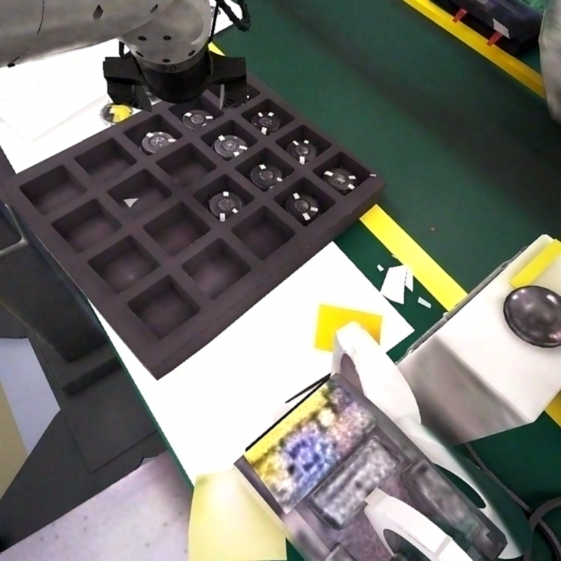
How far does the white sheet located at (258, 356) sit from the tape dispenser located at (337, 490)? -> 8.0 inches
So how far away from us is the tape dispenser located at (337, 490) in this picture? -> 12.2 inches
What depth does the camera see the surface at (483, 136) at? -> 27.9 inches
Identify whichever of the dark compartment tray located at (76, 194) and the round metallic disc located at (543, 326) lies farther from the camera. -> the dark compartment tray
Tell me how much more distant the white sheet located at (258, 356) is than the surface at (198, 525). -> 3.4 inches
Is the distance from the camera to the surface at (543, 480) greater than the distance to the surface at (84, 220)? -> nope
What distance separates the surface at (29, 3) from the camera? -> 6.7 inches
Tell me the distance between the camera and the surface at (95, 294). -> 18.7 inches
